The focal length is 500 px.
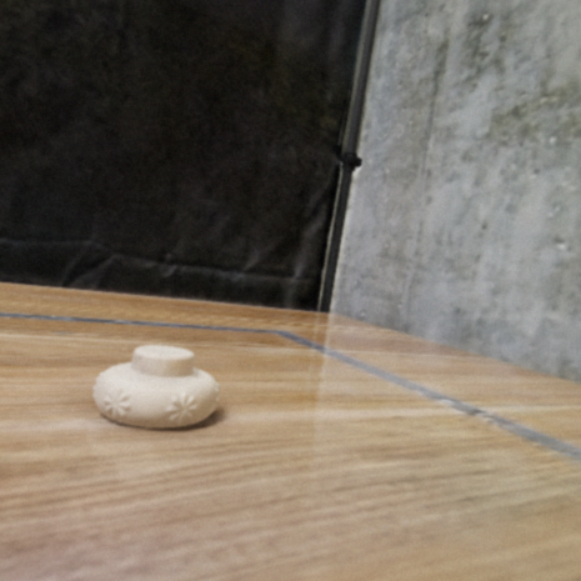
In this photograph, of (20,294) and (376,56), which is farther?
(376,56)

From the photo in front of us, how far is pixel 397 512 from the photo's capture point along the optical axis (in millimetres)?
161

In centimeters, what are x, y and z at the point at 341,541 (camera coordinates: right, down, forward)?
(1.4, 6.8, 14.1)

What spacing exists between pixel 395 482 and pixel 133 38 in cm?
67.8

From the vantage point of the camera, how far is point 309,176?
819 mm

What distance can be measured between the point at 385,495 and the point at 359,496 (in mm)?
10

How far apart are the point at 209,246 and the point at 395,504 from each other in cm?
63.0

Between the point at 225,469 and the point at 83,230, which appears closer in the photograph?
the point at 225,469

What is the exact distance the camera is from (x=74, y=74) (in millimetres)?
640

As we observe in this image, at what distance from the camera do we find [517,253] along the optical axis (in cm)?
56.0

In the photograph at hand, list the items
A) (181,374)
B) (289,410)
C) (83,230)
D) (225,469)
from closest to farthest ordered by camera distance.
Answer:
(225,469), (181,374), (289,410), (83,230)

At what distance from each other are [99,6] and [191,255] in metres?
0.346

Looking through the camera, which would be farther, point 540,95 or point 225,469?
point 540,95

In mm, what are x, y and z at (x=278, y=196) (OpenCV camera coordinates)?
(-19, -151, 799)

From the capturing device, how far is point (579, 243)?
494mm

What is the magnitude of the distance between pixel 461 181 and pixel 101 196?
1.586ft

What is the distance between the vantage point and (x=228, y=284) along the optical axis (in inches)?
30.83

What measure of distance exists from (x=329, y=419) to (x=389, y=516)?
0.308ft

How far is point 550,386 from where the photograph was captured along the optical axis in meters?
0.429

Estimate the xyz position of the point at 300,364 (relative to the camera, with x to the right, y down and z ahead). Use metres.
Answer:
(0.008, 0.055, 0.380)

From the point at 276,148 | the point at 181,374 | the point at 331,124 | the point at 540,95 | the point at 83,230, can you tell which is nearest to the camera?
the point at 181,374

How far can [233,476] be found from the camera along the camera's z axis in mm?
174

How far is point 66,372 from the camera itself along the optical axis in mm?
274
